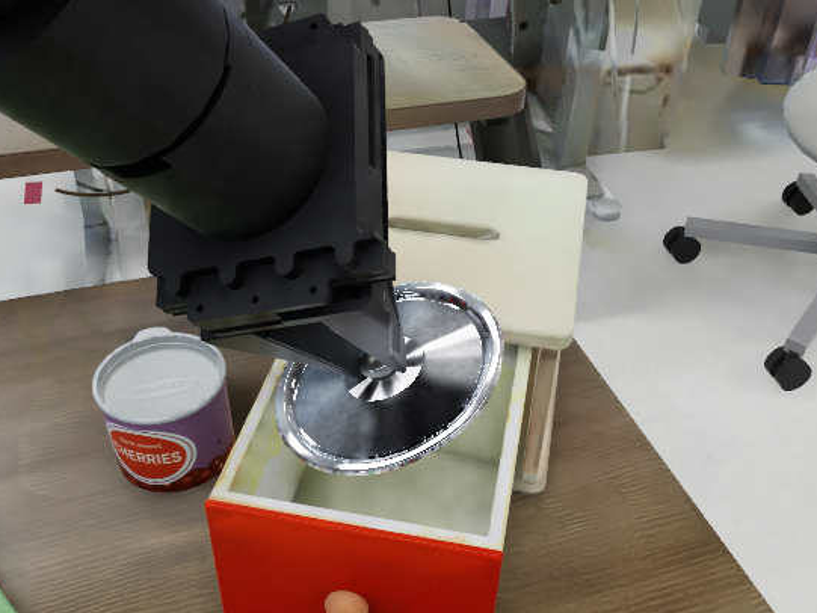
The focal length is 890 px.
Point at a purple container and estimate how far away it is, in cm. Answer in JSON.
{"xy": [200, 435], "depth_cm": 44.8}
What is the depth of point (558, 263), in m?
0.444
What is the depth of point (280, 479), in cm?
41.5
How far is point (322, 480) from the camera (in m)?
0.453
